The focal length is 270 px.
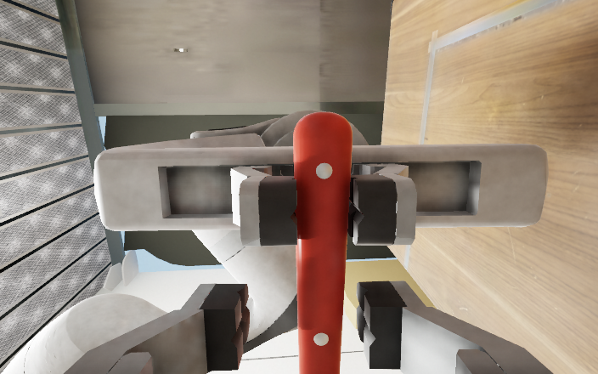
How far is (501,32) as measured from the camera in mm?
348

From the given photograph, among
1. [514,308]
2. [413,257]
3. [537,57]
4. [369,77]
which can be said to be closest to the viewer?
[537,57]

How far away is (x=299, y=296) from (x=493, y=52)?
432 millimetres

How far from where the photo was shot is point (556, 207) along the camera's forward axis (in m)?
0.284

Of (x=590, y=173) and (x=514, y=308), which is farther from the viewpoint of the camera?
(x=514, y=308)

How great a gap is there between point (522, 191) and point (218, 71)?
189.1cm

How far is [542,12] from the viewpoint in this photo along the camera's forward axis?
0.295m

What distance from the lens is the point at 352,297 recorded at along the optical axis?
1579 mm

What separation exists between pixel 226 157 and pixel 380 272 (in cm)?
189.0

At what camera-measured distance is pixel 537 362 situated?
4.9 centimetres

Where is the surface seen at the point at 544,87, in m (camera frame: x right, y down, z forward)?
(0.262, -0.106, 0.294)

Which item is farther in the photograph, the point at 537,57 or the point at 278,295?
the point at 537,57

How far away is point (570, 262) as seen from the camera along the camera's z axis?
272 mm

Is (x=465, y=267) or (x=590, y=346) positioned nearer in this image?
(x=590, y=346)

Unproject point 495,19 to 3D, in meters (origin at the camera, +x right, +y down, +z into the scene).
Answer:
(0.254, -0.216, 0.357)

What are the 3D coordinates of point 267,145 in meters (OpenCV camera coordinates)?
(-0.022, -0.028, 0.187)

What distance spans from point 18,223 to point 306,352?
72.05 inches

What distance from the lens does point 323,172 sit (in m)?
0.072

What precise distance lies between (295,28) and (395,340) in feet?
6.363

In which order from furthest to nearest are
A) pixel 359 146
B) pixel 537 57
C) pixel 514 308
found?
pixel 514 308
pixel 537 57
pixel 359 146

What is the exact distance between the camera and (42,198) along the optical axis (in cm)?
143.9

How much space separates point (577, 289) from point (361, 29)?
1.845m

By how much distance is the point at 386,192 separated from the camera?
0.068 metres
